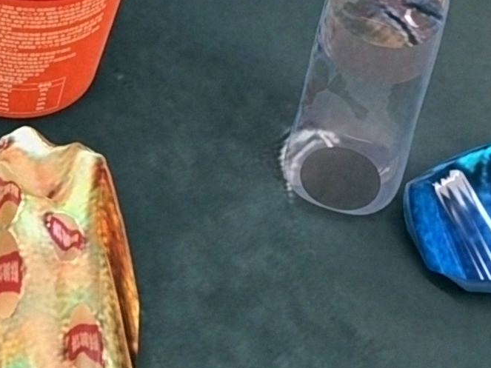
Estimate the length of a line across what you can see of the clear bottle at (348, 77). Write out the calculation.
Physical size ~ 5.7 cm
Opposite edges: (308, 66), (423, 98)
Size in the image = sqrt((423 - 308)**2 + (98 - 66)**2) = 119 px
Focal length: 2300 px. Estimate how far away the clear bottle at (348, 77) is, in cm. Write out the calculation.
Distance = focal length * physical size / size in the image = 2300 * 5.7 / 119 = 110.2 cm
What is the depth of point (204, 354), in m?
1.07
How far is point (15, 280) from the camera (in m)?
1.02
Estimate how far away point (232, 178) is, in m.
1.15
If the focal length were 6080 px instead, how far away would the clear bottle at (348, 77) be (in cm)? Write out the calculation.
Distance = focal length * physical size / size in the image = 6080 * 5.7 / 119 = 291.2 cm
